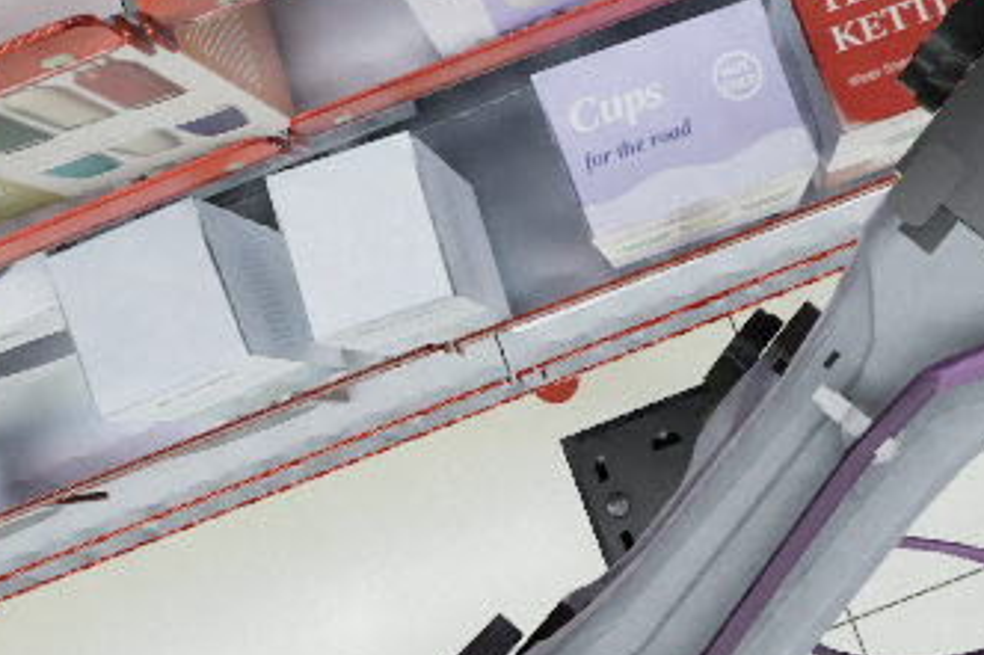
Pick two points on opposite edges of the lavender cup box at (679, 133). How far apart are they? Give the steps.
True size ≈ 13.6 cm
Edge pixels: (566, 173), (796, 93)
Size in the image = sqrt((796 - 566)^2 + (173 - 93)^2) = 244 px
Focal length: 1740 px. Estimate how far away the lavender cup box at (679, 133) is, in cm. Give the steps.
Depth = focal length * true size / size in the image = 1740 * 13.6 / 244 = 97.0 cm
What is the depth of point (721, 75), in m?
0.973
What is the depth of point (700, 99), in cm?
97.1
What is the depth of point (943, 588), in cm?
189.6
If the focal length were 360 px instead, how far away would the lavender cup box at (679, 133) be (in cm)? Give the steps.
Depth = focal length * true size / size in the image = 360 * 13.6 / 244 = 20.1 cm
